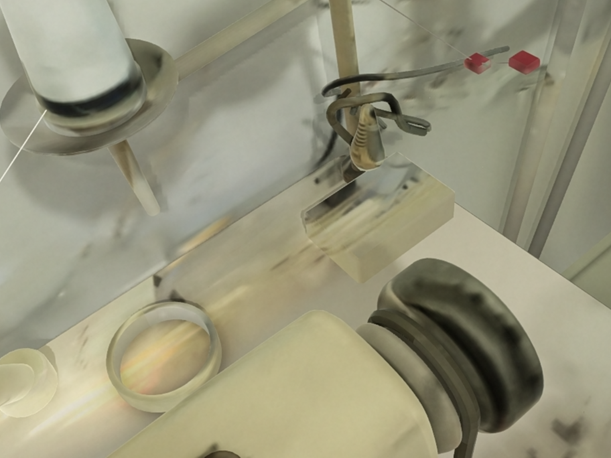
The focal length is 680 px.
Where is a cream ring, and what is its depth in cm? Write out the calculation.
Location: (155, 311)
Opposite edges: (115, 388), (210, 319)
Size in pixels = √((210 - 115)² + (388 - 319)²) = 117 px
Physical size ≈ 9.3 cm
Depth = focal length · physical size / size in pixels = 680 · 9.3 / 117 = 54.1 cm
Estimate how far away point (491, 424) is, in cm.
34.7
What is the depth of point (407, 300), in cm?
35.0
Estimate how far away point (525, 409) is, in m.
0.343
